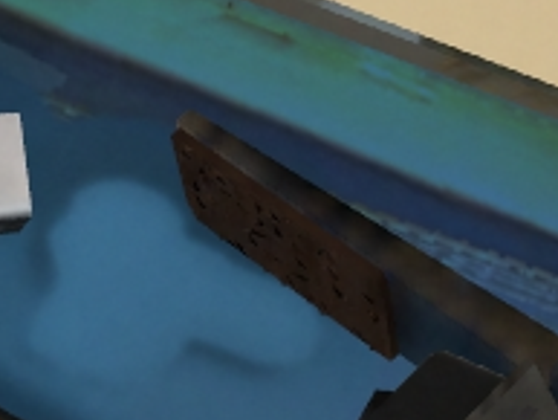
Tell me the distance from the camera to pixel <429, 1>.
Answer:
From the viewpoint of this photo, pixel <429, 1> is 40.2 cm away.
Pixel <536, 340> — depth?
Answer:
Looking through the camera, pixel <536, 340> is about 35.3 cm away.
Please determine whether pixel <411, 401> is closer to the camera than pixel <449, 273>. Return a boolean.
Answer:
True
